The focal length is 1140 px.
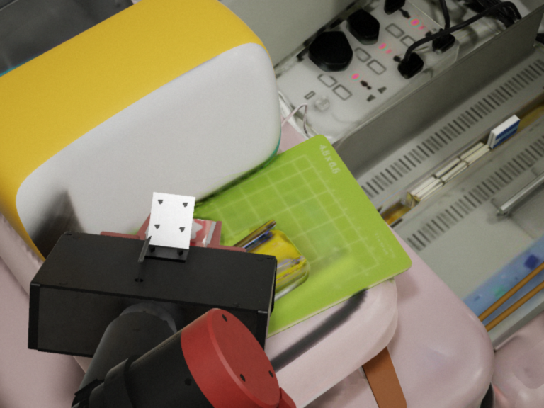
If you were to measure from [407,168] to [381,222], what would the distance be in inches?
14.87

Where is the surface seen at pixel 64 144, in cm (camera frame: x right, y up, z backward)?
(-14.4, 4.1, -79.1)

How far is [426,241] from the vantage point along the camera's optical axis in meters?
1.197

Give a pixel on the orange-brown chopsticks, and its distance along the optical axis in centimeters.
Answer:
(516,306), 115.1 centimeters

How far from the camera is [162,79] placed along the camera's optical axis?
0.821m

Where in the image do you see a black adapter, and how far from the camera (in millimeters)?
(369, 25), 1362 millimeters

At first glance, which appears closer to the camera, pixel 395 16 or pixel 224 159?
pixel 224 159

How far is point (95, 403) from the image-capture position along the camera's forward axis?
0.522 metres

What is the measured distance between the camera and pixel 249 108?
861mm

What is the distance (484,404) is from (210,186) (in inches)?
13.79

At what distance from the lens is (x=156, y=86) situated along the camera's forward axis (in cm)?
81.9

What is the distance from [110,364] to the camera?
58.3 cm

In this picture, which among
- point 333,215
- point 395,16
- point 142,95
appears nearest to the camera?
point 142,95

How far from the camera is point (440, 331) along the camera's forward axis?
95.7cm

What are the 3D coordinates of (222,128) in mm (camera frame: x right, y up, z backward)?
(-37, 56, -852)

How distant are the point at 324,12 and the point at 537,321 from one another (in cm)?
44.1

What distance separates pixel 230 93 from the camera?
84.5cm

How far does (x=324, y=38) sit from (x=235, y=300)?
0.729 m

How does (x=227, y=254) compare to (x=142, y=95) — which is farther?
(x=142, y=95)
